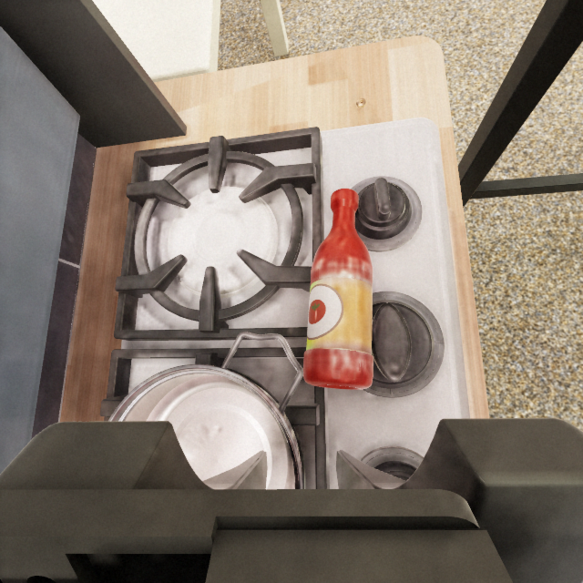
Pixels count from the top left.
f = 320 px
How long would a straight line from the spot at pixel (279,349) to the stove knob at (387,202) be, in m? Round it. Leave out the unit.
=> 0.10
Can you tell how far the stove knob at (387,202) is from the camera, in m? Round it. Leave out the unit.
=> 0.18
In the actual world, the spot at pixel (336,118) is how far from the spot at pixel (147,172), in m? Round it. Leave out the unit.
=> 0.14
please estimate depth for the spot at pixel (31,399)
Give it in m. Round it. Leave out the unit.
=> 0.17
